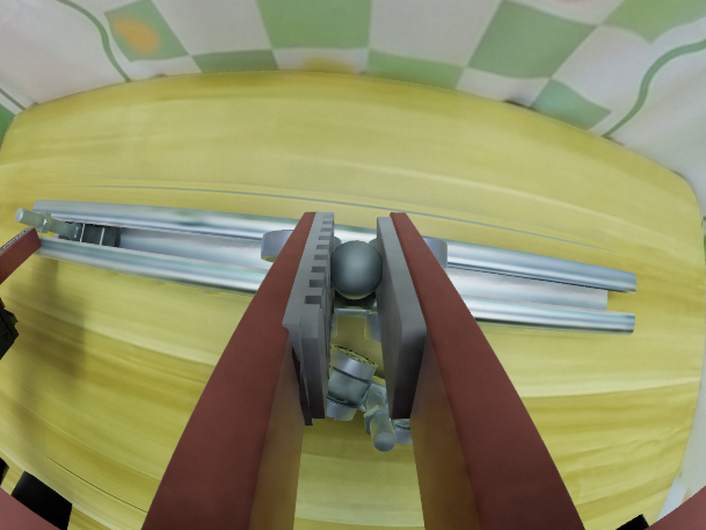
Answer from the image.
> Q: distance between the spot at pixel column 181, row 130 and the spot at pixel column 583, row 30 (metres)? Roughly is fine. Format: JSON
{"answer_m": 0.35}
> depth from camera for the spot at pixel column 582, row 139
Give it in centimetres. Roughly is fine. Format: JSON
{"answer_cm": 25}
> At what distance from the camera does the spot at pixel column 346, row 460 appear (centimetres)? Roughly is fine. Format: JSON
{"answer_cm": 21}
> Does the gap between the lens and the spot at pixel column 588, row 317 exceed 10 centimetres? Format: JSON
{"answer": true}
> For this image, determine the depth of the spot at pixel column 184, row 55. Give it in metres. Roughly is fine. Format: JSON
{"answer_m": 0.23}
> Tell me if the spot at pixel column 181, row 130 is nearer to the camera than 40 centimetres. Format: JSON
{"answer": true}
